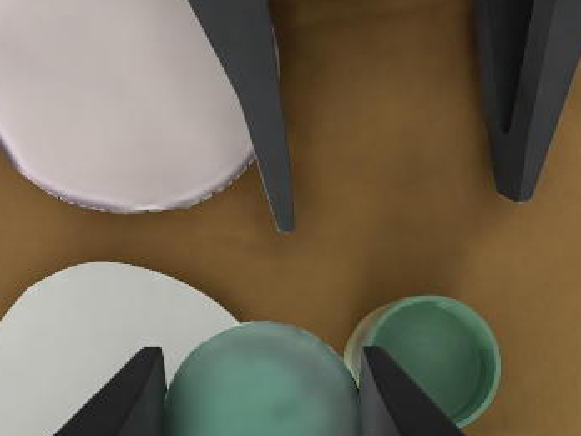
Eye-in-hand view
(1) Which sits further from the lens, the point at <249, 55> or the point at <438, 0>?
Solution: point at <438, 0>
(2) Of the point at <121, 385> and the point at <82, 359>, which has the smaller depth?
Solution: point at <121, 385>
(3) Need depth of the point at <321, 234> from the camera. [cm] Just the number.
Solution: 19.2
